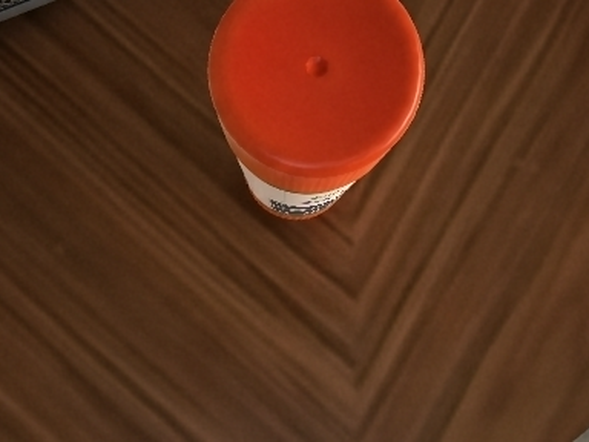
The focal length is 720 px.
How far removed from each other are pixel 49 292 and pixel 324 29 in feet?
0.421

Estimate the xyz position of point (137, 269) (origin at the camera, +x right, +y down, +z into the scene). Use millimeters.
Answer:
(-41, 13, 190)

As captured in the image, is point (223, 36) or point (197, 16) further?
point (197, 16)

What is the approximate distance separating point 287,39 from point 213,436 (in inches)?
5.06

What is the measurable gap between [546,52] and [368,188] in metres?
0.060

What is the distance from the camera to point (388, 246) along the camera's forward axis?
0.192 meters

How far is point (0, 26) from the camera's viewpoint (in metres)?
0.193

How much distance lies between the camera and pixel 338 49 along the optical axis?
8.9 centimetres

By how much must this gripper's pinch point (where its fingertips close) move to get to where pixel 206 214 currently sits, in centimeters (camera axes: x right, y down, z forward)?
(-2.6, -0.9, 11.4)

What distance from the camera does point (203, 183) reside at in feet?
0.629

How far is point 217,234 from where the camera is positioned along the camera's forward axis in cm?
19.1

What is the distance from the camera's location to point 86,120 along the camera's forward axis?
192 millimetres

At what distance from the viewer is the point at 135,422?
188mm

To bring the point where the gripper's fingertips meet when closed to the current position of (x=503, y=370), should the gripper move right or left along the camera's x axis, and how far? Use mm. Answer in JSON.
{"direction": "right", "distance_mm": 53}

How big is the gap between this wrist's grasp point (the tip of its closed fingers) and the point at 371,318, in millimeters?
117

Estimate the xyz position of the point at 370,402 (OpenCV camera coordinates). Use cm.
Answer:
(2.0, 4.7, 19.0)

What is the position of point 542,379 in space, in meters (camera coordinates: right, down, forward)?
(0.065, 0.042, 0.191)

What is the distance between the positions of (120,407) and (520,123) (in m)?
0.130

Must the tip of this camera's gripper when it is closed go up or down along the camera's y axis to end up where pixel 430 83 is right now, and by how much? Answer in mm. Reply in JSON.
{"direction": "up", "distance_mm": 44}

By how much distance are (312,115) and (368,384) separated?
0.117m

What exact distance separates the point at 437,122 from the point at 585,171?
4.1 cm

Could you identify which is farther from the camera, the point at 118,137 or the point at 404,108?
the point at 118,137

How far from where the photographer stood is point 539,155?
0.637ft

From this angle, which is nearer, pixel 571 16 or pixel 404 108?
pixel 404 108

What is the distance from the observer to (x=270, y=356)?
0.623 feet
